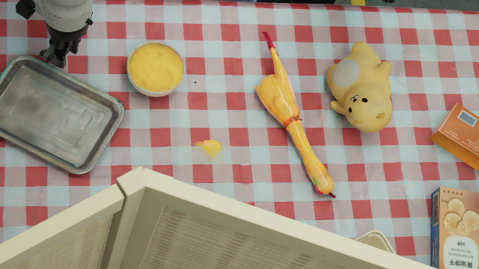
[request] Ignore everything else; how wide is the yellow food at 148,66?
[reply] about 0.11 m
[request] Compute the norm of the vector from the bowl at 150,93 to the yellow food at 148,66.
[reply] about 0.06 m
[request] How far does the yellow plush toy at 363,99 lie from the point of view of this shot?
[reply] about 1.79 m
